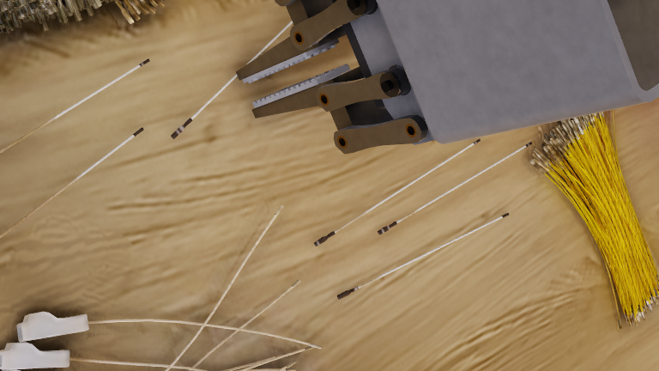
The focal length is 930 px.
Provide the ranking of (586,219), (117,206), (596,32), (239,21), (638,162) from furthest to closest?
(638,162) → (586,219) → (239,21) → (117,206) → (596,32)

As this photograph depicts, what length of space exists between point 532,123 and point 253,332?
17.4 centimetres

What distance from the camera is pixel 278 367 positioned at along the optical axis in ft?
1.48

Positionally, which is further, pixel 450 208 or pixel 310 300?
pixel 450 208

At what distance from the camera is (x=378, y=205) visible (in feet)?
1.64

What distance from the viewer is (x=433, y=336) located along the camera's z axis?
0.51 m

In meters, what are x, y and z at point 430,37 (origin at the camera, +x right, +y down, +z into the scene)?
(0.037, -0.054, 0.340)

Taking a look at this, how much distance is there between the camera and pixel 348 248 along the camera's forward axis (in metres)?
0.48

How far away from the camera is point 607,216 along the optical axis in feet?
1.92

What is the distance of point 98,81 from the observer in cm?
41.7

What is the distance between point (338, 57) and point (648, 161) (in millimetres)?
261

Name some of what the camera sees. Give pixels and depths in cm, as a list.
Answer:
- yellow wire (535, 166): 57.0 cm
- white wire (383, 231): 49.6 cm
- wired connector (45, 319): 37.9 cm

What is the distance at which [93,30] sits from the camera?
418 millimetres

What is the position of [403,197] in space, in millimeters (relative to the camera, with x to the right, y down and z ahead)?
(41, 6, 510)

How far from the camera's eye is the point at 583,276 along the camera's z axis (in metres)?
0.59

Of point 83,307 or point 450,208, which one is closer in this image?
point 83,307

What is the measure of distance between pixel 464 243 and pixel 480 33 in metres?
0.23

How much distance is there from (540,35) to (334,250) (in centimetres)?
20.5
